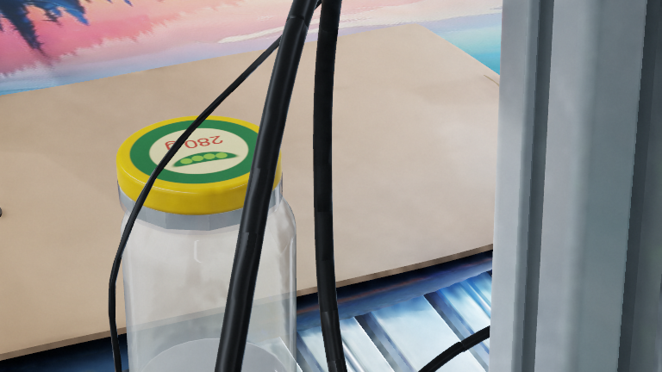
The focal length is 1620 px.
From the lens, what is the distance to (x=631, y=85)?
10.07 inches

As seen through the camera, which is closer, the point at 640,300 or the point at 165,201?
the point at 640,300

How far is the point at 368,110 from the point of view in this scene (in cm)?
98.1

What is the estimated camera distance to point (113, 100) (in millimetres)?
995

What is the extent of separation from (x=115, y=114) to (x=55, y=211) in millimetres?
129

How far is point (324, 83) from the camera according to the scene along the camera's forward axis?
47.3cm

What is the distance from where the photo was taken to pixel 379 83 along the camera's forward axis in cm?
101.7

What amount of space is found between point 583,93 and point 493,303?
59mm

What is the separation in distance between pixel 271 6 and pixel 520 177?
2.938 feet

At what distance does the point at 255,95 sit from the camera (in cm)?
100.4

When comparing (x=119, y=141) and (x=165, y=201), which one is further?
(x=119, y=141)

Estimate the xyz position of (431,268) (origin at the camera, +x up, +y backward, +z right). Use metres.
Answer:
(-0.042, -0.836, 0.052)

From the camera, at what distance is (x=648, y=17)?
0.263 meters

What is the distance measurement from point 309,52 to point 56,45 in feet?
0.575

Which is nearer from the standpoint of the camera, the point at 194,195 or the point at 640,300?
the point at 640,300

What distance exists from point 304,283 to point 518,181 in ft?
1.732

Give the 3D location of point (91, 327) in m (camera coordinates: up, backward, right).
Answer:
(-0.067, -0.762, -0.112)

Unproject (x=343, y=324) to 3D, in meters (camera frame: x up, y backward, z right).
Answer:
(-0.067, -0.792, 0.006)

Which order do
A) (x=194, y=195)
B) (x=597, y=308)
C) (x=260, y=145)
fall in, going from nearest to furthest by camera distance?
(x=597, y=308), (x=260, y=145), (x=194, y=195)

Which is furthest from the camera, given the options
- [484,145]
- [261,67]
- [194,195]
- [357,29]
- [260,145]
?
[357,29]

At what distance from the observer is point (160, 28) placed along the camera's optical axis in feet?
3.695

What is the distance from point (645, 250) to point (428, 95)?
719mm

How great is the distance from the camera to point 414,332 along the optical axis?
78.5 centimetres
